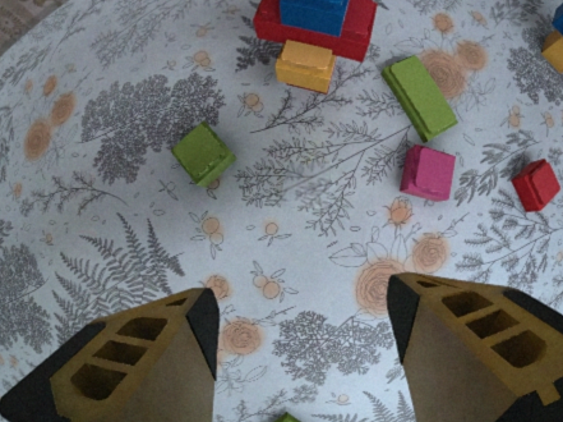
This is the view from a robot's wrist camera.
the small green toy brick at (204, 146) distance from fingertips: 0.134m
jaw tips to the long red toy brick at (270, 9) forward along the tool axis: 0.104m
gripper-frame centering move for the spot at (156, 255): left: 0.102m, down: 0.068m
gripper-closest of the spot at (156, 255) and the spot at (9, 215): the spot at (156, 255)
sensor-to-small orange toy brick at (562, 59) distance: 0.216m
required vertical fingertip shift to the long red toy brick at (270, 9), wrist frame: up: 0.090m
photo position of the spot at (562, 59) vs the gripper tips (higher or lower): higher
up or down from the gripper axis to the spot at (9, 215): down
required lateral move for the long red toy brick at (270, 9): left
